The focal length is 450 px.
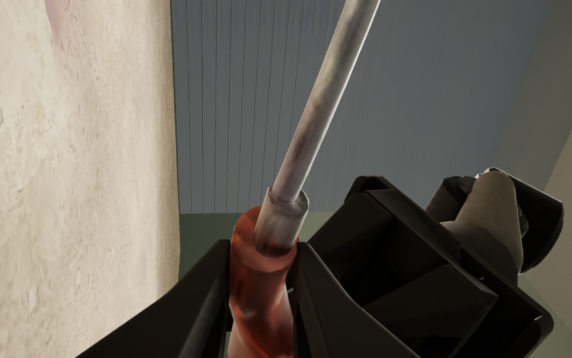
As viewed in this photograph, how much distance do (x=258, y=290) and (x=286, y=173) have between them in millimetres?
31

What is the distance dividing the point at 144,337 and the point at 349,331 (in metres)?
0.030

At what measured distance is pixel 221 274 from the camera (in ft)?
0.308

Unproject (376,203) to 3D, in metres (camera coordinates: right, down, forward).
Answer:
(0.039, 0.011, 0.191)

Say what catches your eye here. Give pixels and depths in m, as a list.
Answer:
- red screwdriver [255,268]: 0.103 m

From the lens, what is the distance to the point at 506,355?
6.66 inches

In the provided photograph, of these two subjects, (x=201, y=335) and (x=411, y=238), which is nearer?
(x=201, y=335)

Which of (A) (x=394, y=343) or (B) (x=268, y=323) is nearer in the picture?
(A) (x=394, y=343)

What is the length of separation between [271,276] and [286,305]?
27 mm

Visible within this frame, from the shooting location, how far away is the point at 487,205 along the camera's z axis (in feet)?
0.809

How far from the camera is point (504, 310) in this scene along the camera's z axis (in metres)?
0.177

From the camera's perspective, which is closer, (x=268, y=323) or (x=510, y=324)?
(x=268, y=323)

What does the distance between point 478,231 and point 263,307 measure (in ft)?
0.493

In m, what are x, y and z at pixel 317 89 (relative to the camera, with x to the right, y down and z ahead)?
(0.006, -0.017, 0.083)

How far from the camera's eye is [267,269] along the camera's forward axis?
103 millimetres

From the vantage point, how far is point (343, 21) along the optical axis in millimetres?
75

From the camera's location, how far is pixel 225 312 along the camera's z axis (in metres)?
0.105

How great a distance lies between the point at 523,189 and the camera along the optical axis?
1.031 ft
